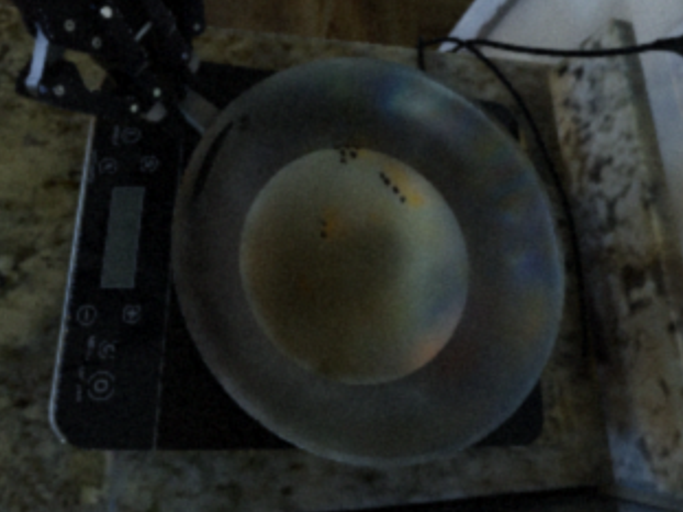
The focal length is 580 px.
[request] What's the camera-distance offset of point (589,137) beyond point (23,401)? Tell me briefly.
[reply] Along the optical axis, point (589,137) is offset behind point (23,401) by 0.130 metres.
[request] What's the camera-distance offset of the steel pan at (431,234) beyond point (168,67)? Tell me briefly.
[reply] Along the optical axis, the steel pan at (431,234) is offset behind point (168,67) by 0.096 metres.
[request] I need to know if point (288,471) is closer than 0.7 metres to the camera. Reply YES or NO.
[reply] YES
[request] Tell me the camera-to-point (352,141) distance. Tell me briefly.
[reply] Seen from the camera, point (352,141) lies at a depth of 0.440 metres.
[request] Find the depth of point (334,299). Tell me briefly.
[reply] The depth of point (334,299) is 0.411 metres.
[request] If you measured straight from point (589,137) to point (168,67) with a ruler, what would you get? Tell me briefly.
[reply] The 3D distance between point (589,137) and point (168,67) comes to 0.402 metres.
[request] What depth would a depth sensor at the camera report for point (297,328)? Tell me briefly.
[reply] Point (297,328) is at a depth of 0.399 metres.
